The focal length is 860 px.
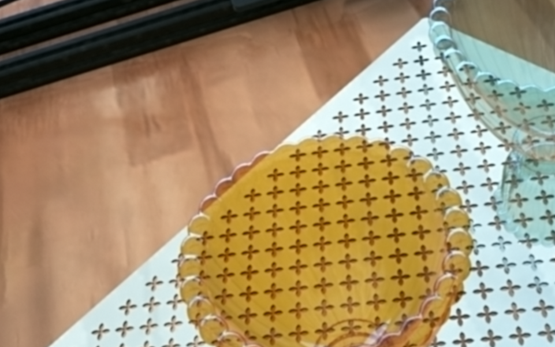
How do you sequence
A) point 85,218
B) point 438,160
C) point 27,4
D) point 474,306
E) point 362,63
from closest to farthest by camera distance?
point 474,306, point 438,160, point 85,218, point 362,63, point 27,4

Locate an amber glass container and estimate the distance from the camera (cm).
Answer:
[274, 239], 23.5 cm

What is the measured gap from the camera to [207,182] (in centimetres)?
53.9

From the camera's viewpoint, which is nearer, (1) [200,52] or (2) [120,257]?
(2) [120,257]

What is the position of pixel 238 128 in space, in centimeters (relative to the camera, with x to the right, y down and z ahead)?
(-2.5, -2.9, 56.4)

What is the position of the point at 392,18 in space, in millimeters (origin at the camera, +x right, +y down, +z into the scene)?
(81, -110, 604)

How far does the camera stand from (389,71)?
1.222 ft

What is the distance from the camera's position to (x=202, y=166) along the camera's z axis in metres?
0.55

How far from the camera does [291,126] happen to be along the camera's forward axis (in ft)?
1.82

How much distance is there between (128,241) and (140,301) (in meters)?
0.20

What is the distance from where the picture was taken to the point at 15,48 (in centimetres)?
66.9

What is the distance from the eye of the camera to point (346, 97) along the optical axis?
368 millimetres

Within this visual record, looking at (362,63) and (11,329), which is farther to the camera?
(362,63)

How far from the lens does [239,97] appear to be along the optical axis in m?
0.58

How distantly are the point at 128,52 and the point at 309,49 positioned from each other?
0.14m

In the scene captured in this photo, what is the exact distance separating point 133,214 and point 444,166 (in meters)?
0.26

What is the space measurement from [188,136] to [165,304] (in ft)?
0.86

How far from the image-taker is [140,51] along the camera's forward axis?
631 mm
